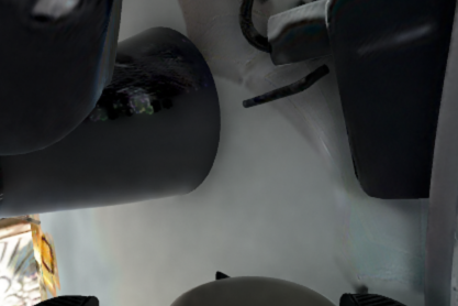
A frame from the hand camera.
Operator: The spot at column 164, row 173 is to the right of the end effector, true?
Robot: No
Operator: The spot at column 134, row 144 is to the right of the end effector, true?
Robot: No
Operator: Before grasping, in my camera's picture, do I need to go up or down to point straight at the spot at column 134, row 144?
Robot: Up
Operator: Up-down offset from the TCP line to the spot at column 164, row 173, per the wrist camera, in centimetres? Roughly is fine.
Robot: Up: 4 cm
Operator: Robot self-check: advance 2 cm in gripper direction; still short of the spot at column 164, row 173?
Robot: Yes
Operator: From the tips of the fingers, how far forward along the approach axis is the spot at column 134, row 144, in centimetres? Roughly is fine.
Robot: 4 cm
